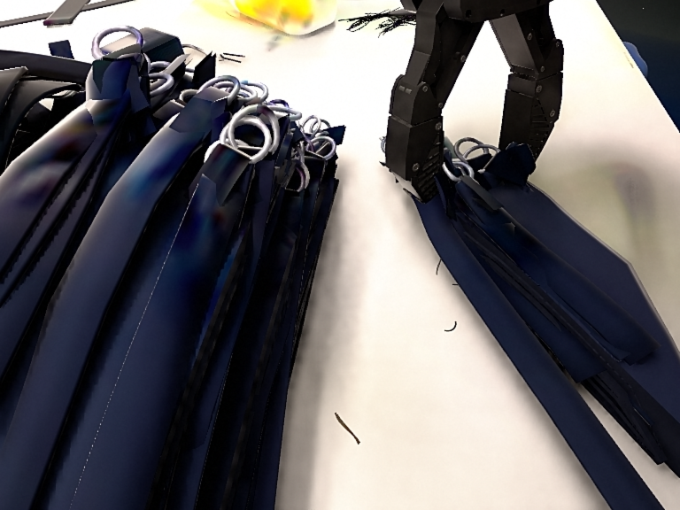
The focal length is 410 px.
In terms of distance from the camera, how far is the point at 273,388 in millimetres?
189

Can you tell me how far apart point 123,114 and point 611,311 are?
0.25 m

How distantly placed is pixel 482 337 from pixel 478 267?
0.138 ft

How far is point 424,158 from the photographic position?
257 mm

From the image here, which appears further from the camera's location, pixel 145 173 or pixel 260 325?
pixel 260 325

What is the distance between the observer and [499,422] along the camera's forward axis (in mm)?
213

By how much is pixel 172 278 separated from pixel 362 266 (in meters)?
0.16

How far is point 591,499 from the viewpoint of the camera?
7.47 inches

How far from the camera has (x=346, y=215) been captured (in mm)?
316

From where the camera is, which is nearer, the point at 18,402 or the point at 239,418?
the point at 18,402

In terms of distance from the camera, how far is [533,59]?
0.830 ft

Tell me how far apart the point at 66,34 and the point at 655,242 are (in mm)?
729

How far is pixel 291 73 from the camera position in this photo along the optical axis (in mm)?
465

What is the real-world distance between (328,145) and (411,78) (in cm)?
10.1

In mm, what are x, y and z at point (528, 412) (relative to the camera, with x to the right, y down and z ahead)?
(100, 83, 216)

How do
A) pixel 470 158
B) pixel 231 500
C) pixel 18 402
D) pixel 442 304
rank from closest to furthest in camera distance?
pixel 18 402
pixel 231 500
pixel 442 304
pixel 470 158

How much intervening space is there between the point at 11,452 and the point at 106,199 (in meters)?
0.08

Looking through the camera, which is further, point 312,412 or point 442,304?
point 442,304

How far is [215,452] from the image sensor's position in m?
0.16

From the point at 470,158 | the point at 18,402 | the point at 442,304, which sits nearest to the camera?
the point at 18,402

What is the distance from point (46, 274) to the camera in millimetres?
130

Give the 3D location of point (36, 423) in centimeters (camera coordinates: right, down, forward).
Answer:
(-8.6, 4.8, 11.6)

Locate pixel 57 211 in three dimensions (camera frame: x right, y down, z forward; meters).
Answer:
(-0.095, -0.015, 0.137)
